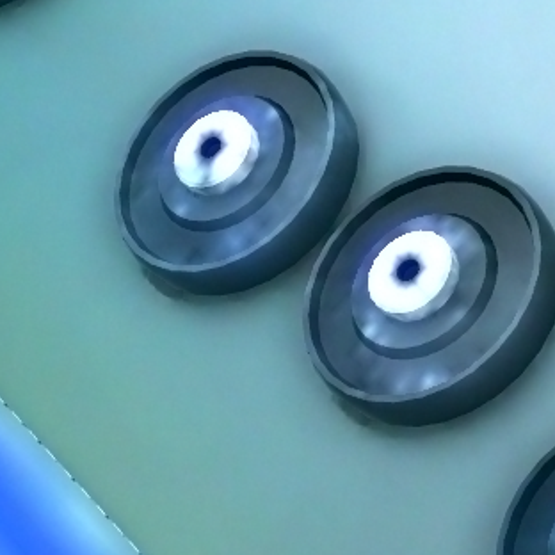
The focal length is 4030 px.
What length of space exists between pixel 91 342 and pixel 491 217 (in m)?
0.138

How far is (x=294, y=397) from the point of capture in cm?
112.7

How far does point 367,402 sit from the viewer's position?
43.10 inches

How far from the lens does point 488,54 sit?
115.4 cm

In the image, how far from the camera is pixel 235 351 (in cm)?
114.7

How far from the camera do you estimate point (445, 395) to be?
1.084 metres

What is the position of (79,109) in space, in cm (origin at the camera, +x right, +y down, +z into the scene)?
(-6.0, -5.1, 122.8)

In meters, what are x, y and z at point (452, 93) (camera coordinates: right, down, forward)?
(0.050, -0.053, 1.154)

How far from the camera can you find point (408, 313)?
1095 millimetres

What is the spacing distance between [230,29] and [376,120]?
0.071 meters

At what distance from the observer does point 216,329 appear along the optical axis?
1.155m

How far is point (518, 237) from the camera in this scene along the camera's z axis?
3.605 feet

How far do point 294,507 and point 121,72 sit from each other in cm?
18.1

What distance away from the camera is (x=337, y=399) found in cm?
111.9

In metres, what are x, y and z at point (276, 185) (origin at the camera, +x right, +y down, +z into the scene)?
(0.000, -0.026, 1.152)

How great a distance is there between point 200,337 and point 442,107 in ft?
0.313

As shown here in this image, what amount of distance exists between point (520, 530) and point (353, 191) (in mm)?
145
